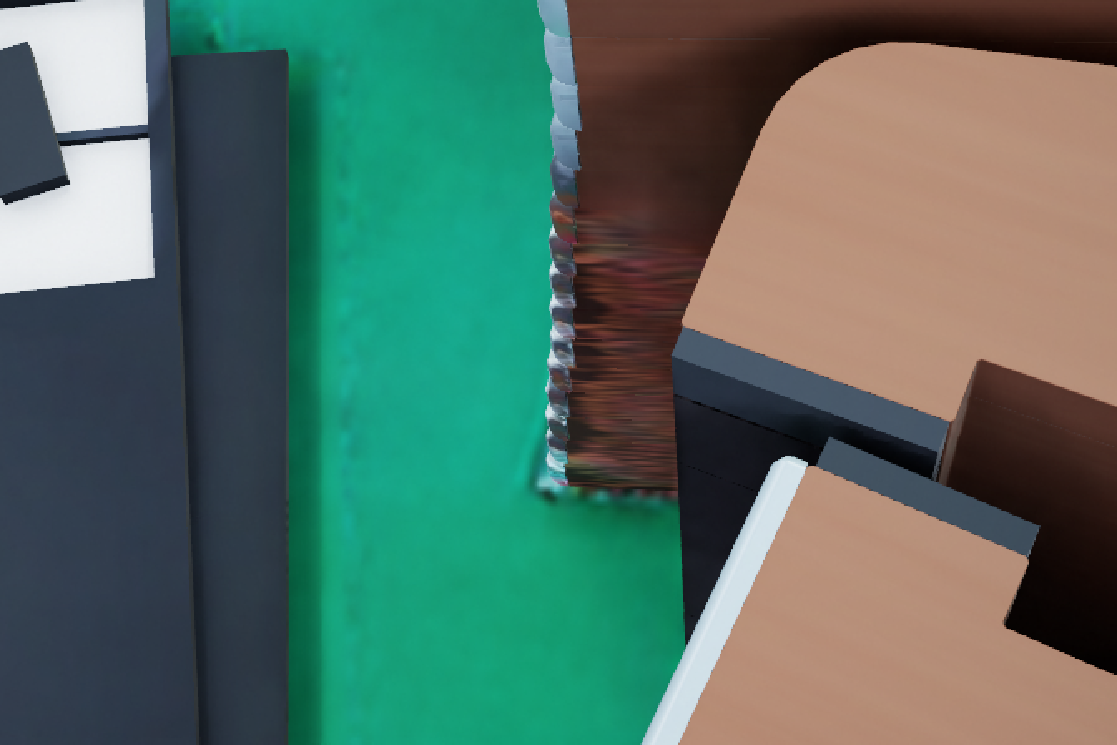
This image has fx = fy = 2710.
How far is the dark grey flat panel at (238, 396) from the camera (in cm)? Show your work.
Real span ≈ 2.3 cm
Endpoints: (184, 396), (288, 396)
Apparent span = 288 − 184 = 104 px
Depth = focal length × real span ÷ apparent span = 2710 × 2.3 ÷ 104 = 59.9 cm
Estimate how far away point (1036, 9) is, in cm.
36.6
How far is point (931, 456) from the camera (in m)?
0.344
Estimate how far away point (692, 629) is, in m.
0.487
